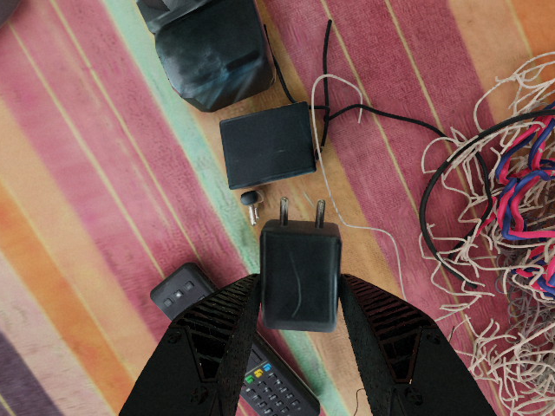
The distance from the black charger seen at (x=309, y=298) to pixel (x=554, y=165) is 0.221 metres.
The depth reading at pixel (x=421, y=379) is 0.066 metres.
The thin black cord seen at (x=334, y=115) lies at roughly 0.183 metres from the camera.
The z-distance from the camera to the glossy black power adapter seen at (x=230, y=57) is 0.150 metres.
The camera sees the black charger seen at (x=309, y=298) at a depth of 0.119 metres.
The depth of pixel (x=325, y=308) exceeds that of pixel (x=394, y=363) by 0.048 metres.
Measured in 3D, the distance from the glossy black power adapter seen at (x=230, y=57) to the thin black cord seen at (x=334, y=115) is 0.084 metres.
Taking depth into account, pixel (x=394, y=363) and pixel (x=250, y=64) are 0.170 metres apart.
